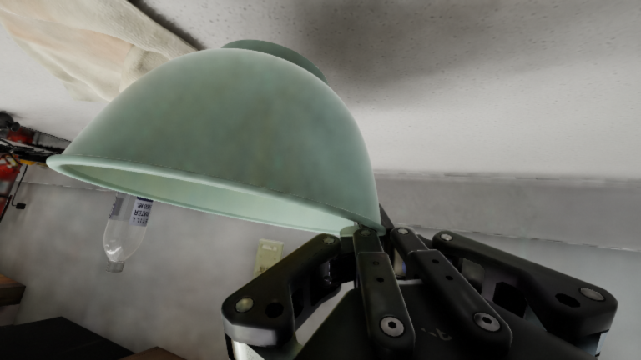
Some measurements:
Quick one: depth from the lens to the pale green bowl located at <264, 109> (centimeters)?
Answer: Roughly 9.2 centimeters
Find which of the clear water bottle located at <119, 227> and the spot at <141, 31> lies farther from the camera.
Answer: The clear water bottle located at <119, 227>
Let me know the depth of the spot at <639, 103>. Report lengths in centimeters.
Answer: Roughly 22.1 centimeters
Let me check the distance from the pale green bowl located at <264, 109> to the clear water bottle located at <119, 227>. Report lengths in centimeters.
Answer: Roughly 65.0 centimeters
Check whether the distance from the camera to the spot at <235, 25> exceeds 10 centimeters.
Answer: Yes
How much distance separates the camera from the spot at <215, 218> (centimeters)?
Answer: Roughly 71.8 centimeters
